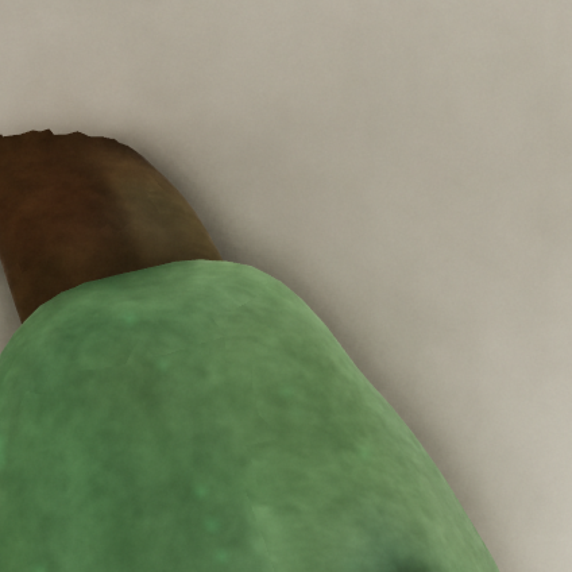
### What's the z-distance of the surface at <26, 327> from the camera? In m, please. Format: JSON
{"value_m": 0.134}

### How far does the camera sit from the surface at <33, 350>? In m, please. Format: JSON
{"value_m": 0.130}

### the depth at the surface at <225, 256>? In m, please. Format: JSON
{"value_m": 0.158}

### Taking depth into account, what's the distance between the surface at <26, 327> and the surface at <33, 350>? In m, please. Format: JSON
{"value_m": 0.004}

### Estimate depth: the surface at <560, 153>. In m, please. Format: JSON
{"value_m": 0.156}

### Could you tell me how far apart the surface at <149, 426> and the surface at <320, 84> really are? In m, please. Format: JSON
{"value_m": 0.049}

